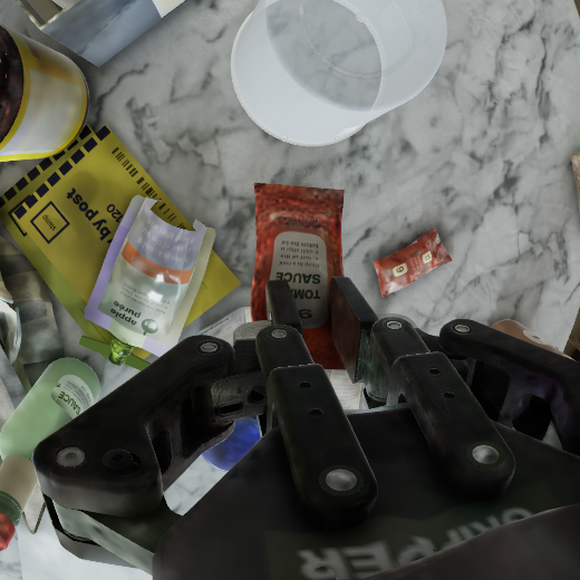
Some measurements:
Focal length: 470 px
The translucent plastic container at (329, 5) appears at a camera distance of 17.7 centimeters.
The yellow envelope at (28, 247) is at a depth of 32.2 centimeters.
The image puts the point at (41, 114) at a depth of 21.8 centimeters.
